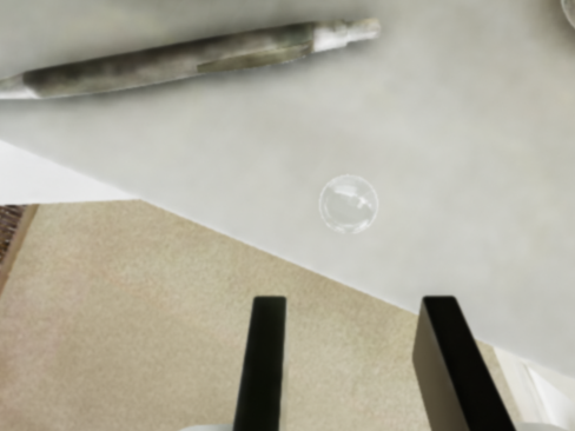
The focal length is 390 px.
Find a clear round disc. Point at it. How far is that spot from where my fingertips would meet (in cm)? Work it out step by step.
Where the fingertips would meet: pixel (352, 327), depth ~ 9.1 cm
Clear round disc: pixel (345, 209), depth ~ 12.5 cm
Ahead = object depth - fingertip depth = 12.5 - 9.1 = 3.4 cm
Right of the fingertips ~ 0.2 cm
Down from the fingertips ~ -2.4 cm
Distance = sqrt(ahead**2 + right**2 + down**2) = sqrt(3.4**2 + 0.2**2 + (-2.4)**2) = 4.2 cm
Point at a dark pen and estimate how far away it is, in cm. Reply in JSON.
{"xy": [48, 80], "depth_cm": 12.3}
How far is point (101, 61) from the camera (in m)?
0.123
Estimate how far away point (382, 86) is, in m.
0.135
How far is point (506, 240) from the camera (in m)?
0.133
